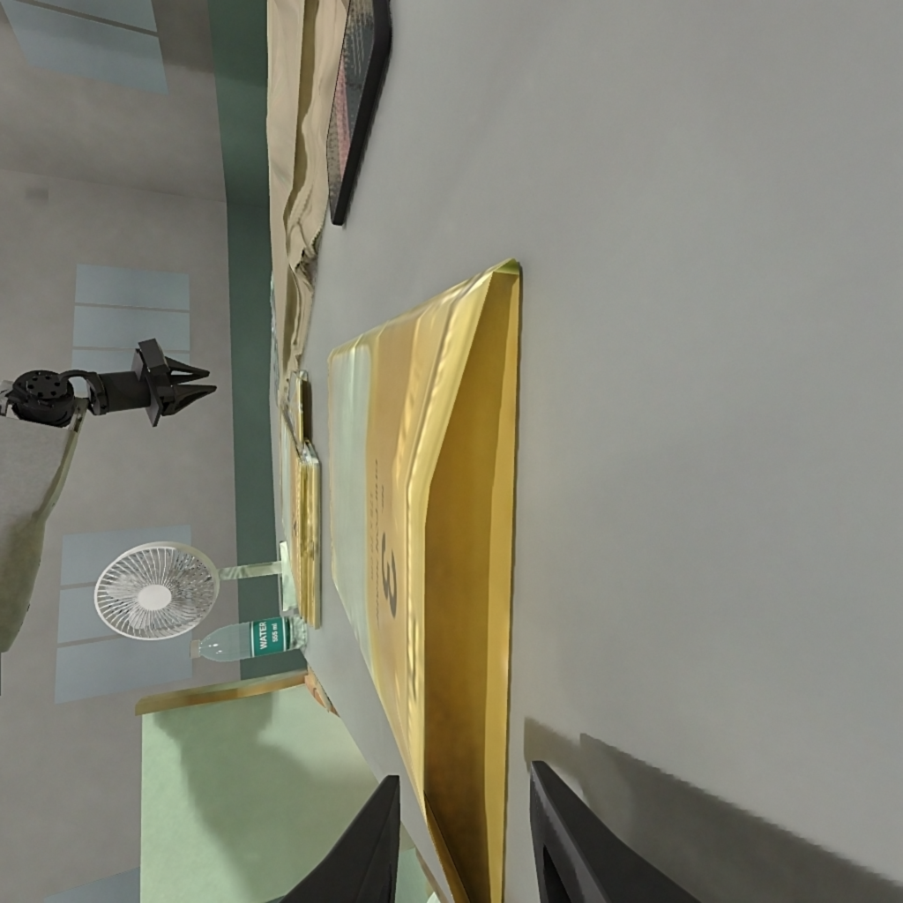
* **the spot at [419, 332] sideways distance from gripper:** left: 16 millimetres
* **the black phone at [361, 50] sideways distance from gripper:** left: 55 millimetres
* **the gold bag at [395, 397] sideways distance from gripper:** left: 28 millimetres
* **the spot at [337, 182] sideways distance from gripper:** left: 90 millimetres
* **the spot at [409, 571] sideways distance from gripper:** left: 17 millimetres
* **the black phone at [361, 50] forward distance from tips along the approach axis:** 201 millimetres
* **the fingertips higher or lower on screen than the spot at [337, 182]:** lower
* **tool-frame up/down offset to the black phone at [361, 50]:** up: 288 millimetres
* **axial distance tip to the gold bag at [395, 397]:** 118 millimetres
